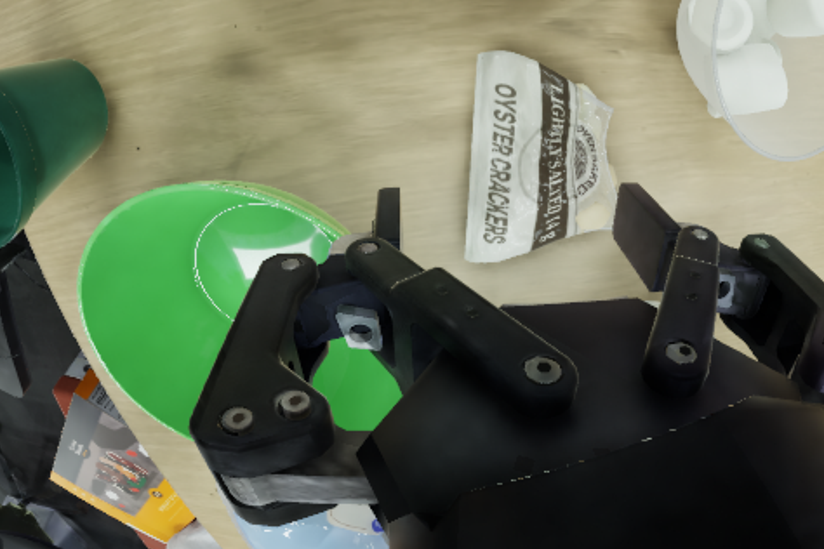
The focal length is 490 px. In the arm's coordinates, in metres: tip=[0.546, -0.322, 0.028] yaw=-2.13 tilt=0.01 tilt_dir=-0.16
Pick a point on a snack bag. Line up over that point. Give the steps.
Snack bag: pixel (546, 200)
Where the gripper would land: (489, 152)
Error right in the picture: about 0.025 m
Error up in the picture: about -0.020 m
Picture right, in the arm's axes = (cos(yaw), sin(yaw)) = (cos(-2.13), sin(-2.13)) = (-0.531, -0.848)
Picture up, in the arm's axes = (-sin(yaw), cos(yaw)) = (0.848, -0.531)
Move = error right * picture right + error up * picture up = 0.025 * (-0.531, -0.848) + (-0.020) * (0.848, -0.531) = (-0.030, -0.011) m
Target = tip + move = (0.546, -0.322) + (-0.030, -0.011) = (0.516, -0.333) m
Length of the move = sqrt((-0.030)^2 + (-0.011)^2) = 0.032 m
Already lined up (within 0.02 m)? 0.032 >= 0.02, so no
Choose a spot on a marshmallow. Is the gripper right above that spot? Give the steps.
Marshmallow: pixel (809, 7)
Where the gripper would land: (489, 152)
Error right in the picture: about 0.126 m
Error up in the picture: about 0.080 m
Picture right, in the arm's axes = (cos(yaw), sin(yaw)) = (cos(-2.13), sin(-2.13)) = (-0.531, -0.848)
Picture up, in the arm's axes = (-sin(yaw), cos(yaw)) = (0.848, -0.531)
Move = error right * picture right + error up * picture up = 0.126 * (-0.531, -0.848) + 0.080 * (0.848, -0.531) = (0.001, -0.149) m
Target = tip + move = (0.546, -0.322) + (0.001, -0.149) = (0.547, -0.471) m
Length of the move = sqrt(0.001^2 + (-0.149)^2) = 0.149 m
Lined up (within 0.02 m)? 0.149 >= 0.02, so no
